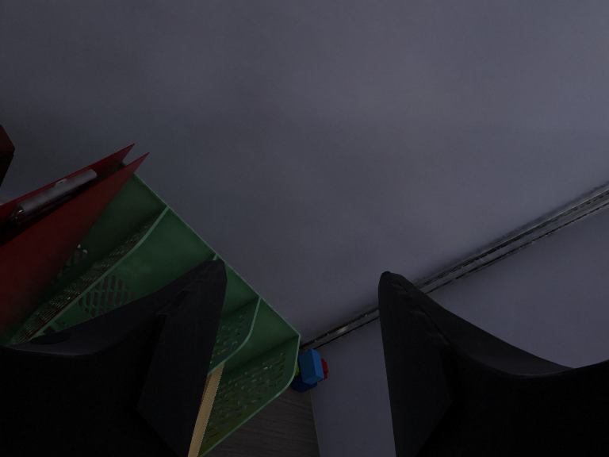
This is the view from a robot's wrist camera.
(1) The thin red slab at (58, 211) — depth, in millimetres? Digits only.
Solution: 348
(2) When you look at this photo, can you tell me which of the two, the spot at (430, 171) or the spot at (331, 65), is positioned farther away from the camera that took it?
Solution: spot at (430, 171)
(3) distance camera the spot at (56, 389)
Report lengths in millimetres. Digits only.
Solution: 60
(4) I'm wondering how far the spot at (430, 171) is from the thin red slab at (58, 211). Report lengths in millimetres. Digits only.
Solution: 598
